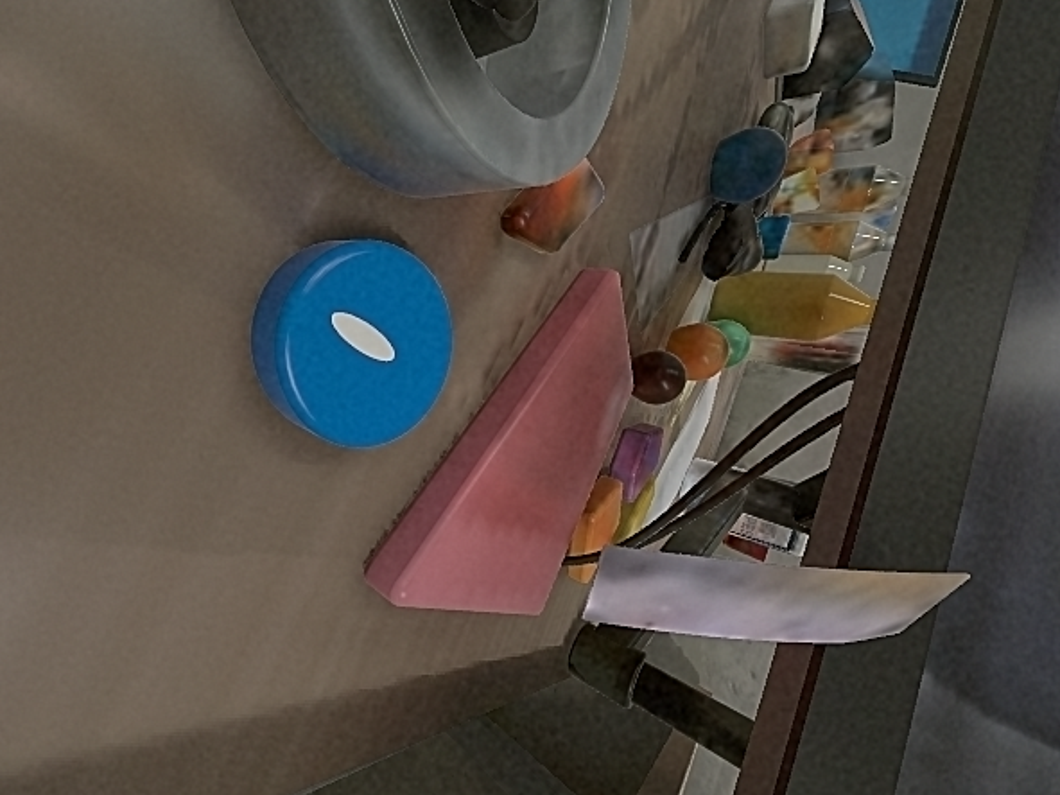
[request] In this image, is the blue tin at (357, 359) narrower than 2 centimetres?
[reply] no
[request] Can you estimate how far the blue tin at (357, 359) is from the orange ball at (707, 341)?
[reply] About 37.1 centimetres.
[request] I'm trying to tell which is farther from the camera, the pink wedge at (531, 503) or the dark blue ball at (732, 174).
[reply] Farther: the dark blue ball
